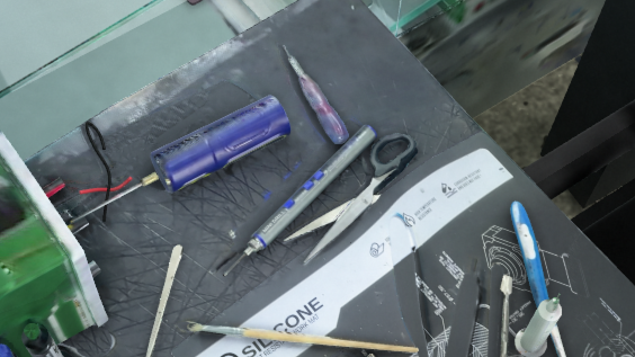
**Question:** Need depth of the point at column 596, row 195 from the camera. Measure in inches.
**Answer:** About 69.7 inches

**Question:** Work out how far the point at column 301, row 351 is from the camera's viewpoint. Measure in inches.
**Answer:** About 37.2 inches

**Question:** how far is the point at column 82, row 314 from the point at column 596, row 195 in real life
Measure in inches.
**Answer:** About 41.8 inches

**Question:** Work out how far the point at column 82, row 314 is from the camera's viewpoint. Measure in inches.
**Answer:** About 36.1 inches

